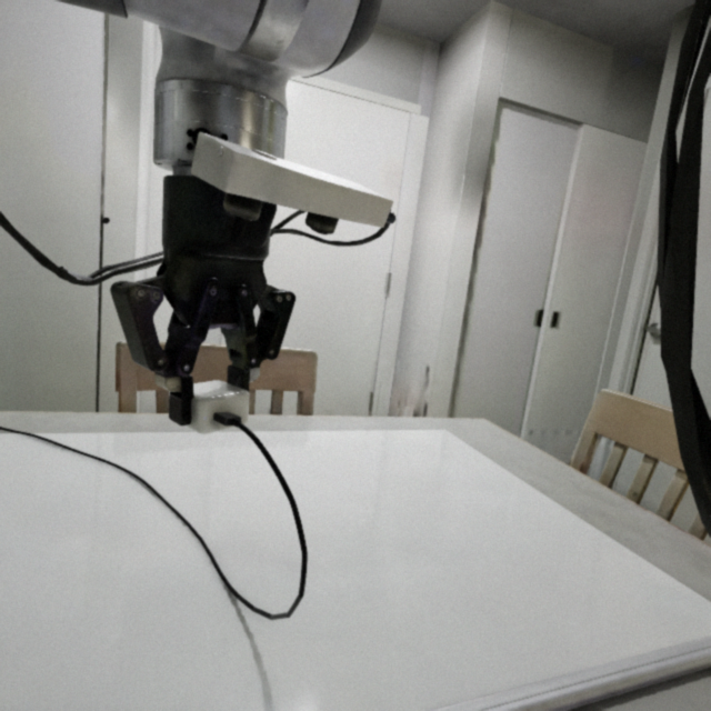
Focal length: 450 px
Input: Estimate how far the spot at pixel <101, 514> lies from the phone charger near <211, 400> in the physical scene.
Output: About 31.3 cm.
Input: Answer this for the image: the spot at pixel <603, 419> closer to the camera than the black charging cable near <291, 503>? True or false?
Output: False.
Input: Please report the distance between the lens and the phone charger near <211, 400>.
Output: About 32.7 cm.
Input: Could you estimate how far the spot at pixel <101, 514> is from the camera?
Output: About 52.3 cm.
Input: What's the depth to the spot at pixel <139, 709>?
Output: About 30.2 cm.
